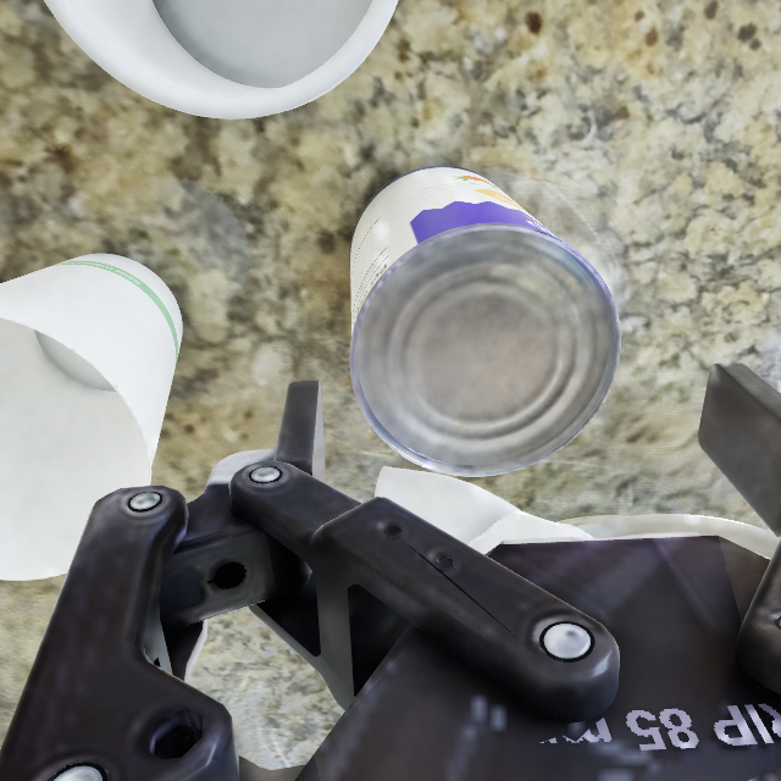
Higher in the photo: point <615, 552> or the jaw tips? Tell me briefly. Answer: The jaw tips are higher in the photo.
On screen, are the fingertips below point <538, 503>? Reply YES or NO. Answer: NO.
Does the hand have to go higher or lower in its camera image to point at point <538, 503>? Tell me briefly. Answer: Looks like down.
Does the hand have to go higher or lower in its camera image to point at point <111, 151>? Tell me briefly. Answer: Looks like up.
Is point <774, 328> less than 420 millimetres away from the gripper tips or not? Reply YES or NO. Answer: YES
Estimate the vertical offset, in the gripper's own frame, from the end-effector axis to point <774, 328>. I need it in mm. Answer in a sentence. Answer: It's 39 millimetres down.
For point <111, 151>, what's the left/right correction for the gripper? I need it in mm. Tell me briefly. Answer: Approximately 130 millimetres left.
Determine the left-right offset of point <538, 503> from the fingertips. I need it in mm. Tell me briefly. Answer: Looks like 52 millimetres right.
